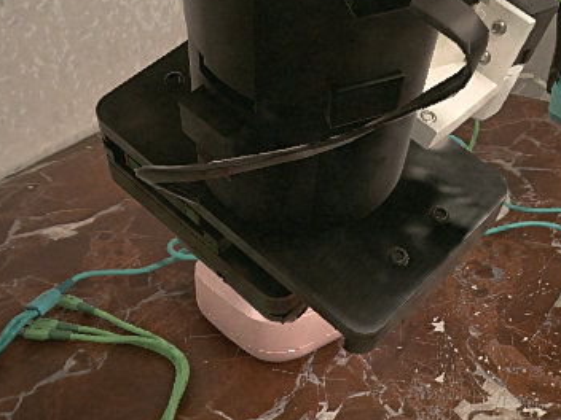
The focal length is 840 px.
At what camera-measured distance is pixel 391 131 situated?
0.196 m

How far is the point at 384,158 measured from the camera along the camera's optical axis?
0.205 metres

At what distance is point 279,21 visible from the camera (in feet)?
0.513

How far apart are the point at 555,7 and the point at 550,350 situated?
0.921 ft

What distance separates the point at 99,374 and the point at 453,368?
0.206 meters

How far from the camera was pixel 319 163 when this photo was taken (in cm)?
19.5

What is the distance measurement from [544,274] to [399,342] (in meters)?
0.130

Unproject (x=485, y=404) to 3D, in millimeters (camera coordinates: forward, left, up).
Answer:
(466, -115, -110)

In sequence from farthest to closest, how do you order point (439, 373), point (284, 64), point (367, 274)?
point (439, 373) > point (367, 274) > point (284, 64)

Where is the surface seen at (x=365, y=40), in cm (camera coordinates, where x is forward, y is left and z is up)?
(16.0, -1.6, 3.2)

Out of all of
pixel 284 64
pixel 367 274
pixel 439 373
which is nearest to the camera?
pixel 284 64

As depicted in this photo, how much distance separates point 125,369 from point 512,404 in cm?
22.5

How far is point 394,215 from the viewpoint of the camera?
8.90 inches

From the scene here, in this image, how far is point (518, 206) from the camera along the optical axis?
66.0 centimetres

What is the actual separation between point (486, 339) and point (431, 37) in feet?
1.225

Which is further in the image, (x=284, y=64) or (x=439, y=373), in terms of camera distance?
(x=439, y=373)

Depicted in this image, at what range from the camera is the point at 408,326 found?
531 millimetres

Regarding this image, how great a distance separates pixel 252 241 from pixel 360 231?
0.028 meters

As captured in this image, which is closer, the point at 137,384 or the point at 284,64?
the point at 284,64

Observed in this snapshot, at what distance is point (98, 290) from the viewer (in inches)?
22.93

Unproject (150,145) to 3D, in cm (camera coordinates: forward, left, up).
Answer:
(23.7, 3.5, 1.8)

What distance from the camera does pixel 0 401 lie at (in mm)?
492
